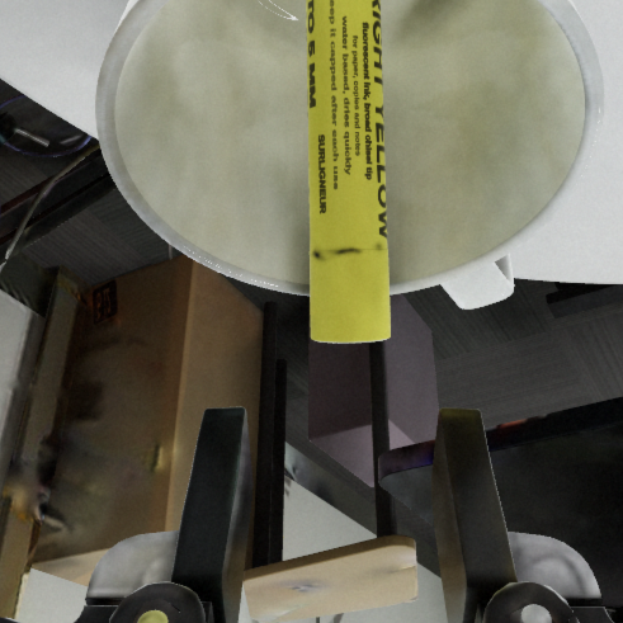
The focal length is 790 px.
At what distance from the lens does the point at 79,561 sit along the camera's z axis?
1269 mm

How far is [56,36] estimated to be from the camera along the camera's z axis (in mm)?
239

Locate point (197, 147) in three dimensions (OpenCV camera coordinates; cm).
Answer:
(-2.6, -3.8, 18.6)

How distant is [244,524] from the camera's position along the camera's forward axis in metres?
0.134

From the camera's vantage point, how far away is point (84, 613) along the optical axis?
10.7 cm

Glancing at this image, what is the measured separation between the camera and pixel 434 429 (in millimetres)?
1543

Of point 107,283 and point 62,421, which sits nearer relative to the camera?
point 62,421

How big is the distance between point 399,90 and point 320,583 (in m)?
1.198

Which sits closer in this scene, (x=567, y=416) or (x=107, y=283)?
(x=567, y=416)

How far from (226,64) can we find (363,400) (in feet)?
3.972

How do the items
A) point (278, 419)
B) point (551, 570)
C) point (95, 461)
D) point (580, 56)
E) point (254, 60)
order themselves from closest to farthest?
point (551, 570), point (580, 56), point (254, 60), point (95, 461), point (278, 419)

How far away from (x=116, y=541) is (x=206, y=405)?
0.891ft

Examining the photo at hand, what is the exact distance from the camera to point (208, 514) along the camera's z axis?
11.7 centimetres

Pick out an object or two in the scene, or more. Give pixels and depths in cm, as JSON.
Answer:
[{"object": "yellow marker", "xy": [345, 281], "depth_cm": 17.1}]

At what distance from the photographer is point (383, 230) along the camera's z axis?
175 mm

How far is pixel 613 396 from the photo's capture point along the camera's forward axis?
196.4cm

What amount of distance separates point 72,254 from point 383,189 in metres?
1.411

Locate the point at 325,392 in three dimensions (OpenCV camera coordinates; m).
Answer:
(0.025, 0.148, 1.440)
